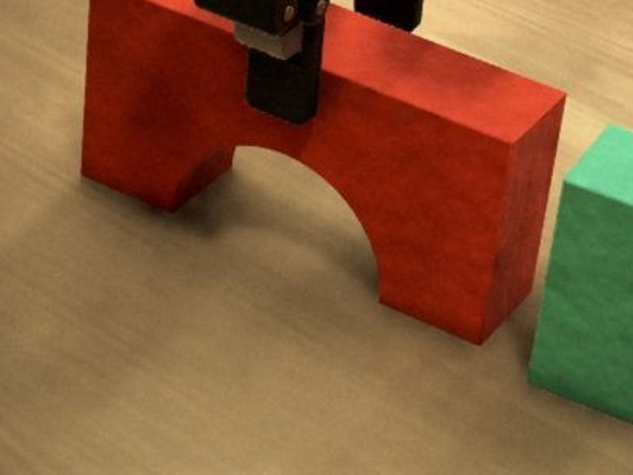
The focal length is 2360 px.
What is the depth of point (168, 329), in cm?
70.7
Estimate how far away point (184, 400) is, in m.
0.680
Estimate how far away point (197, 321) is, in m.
0.712
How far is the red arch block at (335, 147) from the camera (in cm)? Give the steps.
True size ≈ 15.4 cm
Opposite edges: (86, 52), (543, 227)
Size in the image = sqrt((543 - 86)^2 + (227 - 52)^2) = 489 px
Depth = focal length * true size / size in the image = 2360 * 15.4 / 489 = 74.3 cm
